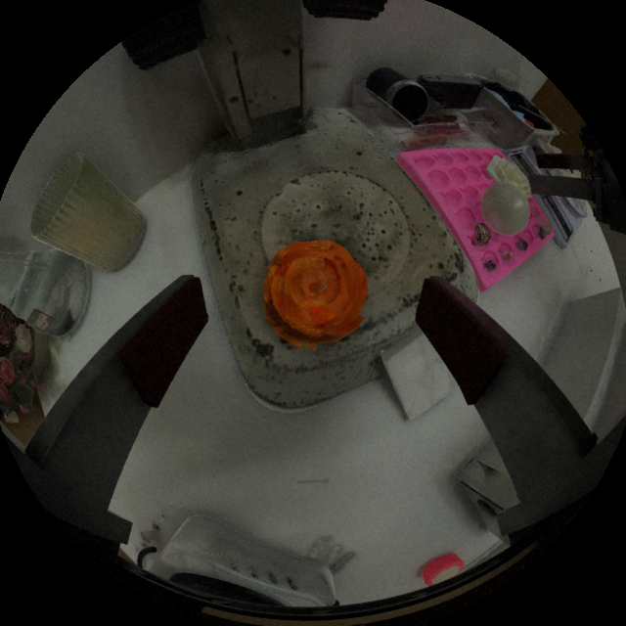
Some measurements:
What's the range from the camera to the orange rose @ (293, 325)? 11.1cm.
What's the range from the camera to pixel (567, 319)? 14.2cm.
What's the range from the camera to the dark rectangular slab @ (430, 91)? 13.1cm.
What's the range from the camera to the ribbed cup @ (103, 235)? 10.9cm.
What's the range from the camera to the off-white ball @ (501, 217)? 12.5cm.
What's the range from the camera to pixel (504, 267)? 14.7cm.
